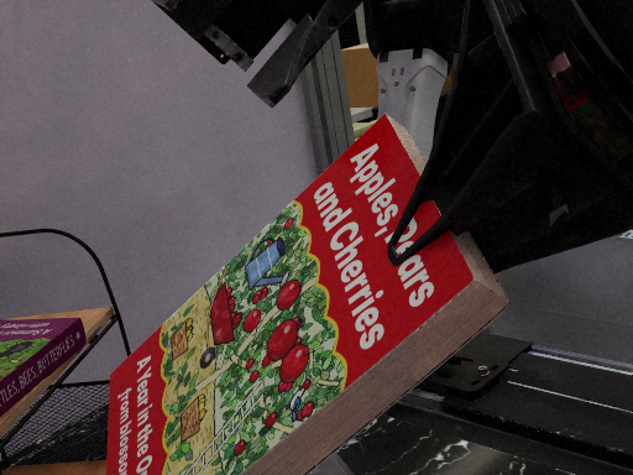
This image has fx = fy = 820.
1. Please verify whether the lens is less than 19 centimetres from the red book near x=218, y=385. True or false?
False
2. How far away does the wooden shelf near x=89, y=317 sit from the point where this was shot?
71.4 centimetres
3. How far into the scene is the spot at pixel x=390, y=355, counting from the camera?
27.6 centimetres
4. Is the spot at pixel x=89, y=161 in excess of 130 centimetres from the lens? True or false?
False
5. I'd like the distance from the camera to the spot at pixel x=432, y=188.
31.0 centimetres
